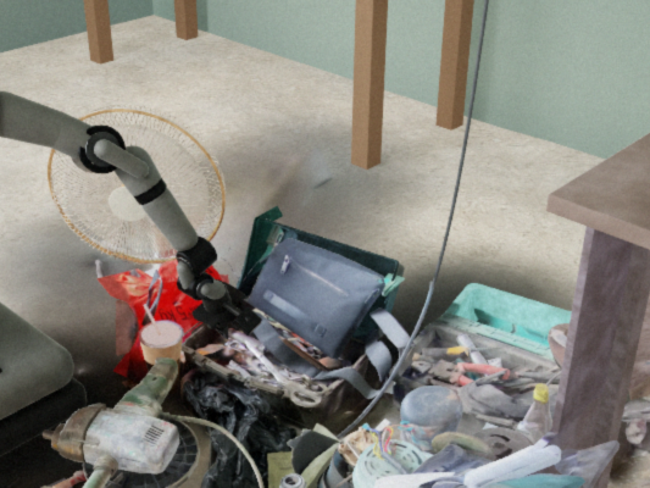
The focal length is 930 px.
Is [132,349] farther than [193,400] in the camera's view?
Yes

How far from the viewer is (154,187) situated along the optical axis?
1747 millimetres

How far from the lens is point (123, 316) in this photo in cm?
198.6

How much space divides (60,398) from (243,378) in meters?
0.355

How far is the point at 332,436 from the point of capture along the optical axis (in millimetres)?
1765

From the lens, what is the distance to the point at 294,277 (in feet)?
6.539

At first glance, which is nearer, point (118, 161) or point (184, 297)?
point (118, 161)

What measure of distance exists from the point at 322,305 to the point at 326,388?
0.189 meters

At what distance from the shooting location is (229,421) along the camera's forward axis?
6.043 feet

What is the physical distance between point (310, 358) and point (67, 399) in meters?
0.480

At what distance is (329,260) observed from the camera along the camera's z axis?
1993 mm

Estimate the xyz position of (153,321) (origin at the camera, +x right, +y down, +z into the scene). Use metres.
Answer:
(-0.349, 0.157, 1.897)

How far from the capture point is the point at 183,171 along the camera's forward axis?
1.851 metres

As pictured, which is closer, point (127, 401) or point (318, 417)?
point (127, 401)

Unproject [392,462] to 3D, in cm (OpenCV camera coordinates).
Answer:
(10.4, 34.1, 145.3)

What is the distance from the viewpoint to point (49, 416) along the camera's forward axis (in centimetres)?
178.5

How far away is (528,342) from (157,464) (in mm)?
884
